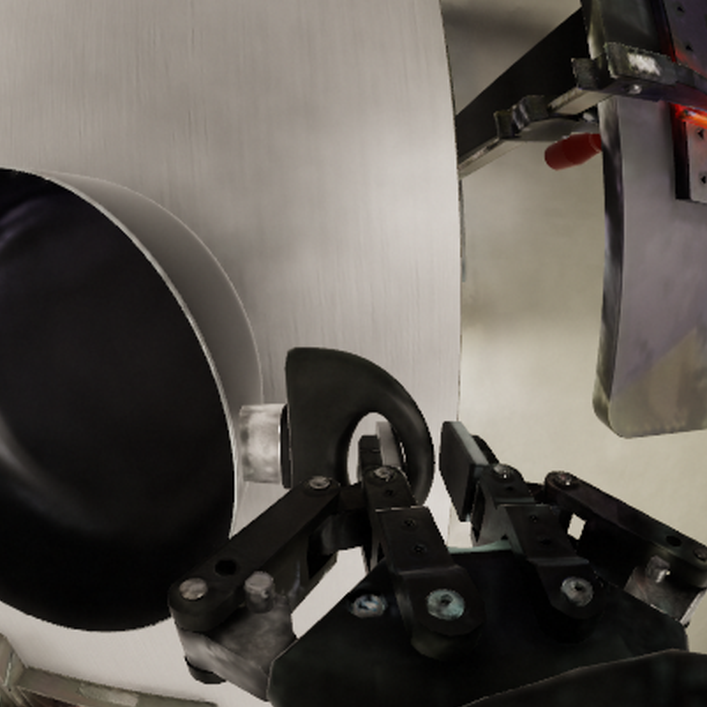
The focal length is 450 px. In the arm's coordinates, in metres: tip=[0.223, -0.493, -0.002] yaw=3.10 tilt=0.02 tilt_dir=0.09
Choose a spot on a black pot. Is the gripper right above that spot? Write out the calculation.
Black pot: at (80, 335)
Going straight down, the gripper lands at: (390, 368)
Gap right in the image: about -0.191 m
Gap up in the image: about 0.023 m
Image right, in the arm's axes = (cos(yaw), sin(yaw)) = (cos(3.10), sin(3.10)) = (-0.999, 0.042)
Image up, in the arm's axes = (-sin(yaw), cos(yaw)) = (-0.042, -0.999)
Move = gap right * image right + gap up * image up = -0.191 * (-0.999, 0.042) + 0.023 * (-0.042, -0.999) = (0.190, -0.031) m
Target = tip + move = (0.223, -0.493) + (0.190, -0.031) = (0.413, -0.524) m
Distance to move = sqrt(0.190^2 + (-0.031)^2) = 0.193 m
Lined up (within 0.02 m)? 0.193 >= 0.02, so no
